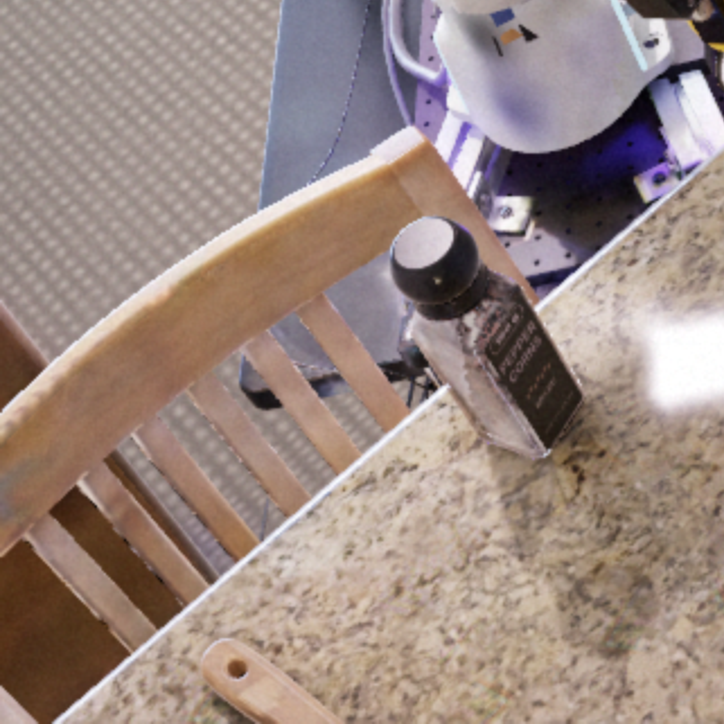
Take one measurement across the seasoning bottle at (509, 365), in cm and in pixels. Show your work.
Physical size ≈ 7.1 cm
Edge pixels: (453, 399), (552, 340)
Apparent size = √((552 − 453)² + (399 − 340)²) = 115 px
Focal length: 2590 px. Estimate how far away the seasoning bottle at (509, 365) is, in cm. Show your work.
Distance = focal length × physical size ÷ apparent size = 2590 × 7.1 ÷ 115 = 159.9 cm
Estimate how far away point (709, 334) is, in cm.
158.4
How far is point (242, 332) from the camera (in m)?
1.695
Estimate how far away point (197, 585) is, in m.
1.771
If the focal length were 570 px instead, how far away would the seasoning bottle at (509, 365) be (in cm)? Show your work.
Distance = focal length × physical size ÷ apparent size = 570 × 7.1 ÷ 115 = 35.2 cm
